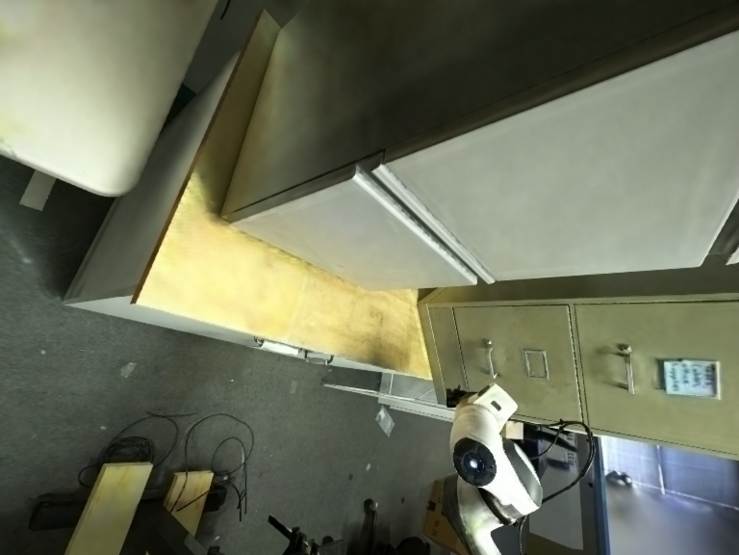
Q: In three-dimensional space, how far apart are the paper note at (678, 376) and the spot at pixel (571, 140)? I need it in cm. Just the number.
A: 74.8
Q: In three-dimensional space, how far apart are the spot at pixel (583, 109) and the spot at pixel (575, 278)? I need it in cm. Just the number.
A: 81.9
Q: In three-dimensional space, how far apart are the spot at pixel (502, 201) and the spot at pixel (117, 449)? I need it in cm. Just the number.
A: 145.0
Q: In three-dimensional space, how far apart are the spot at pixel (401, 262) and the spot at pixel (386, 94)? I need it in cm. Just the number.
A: 27.2
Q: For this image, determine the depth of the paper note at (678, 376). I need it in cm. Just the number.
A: 66.8
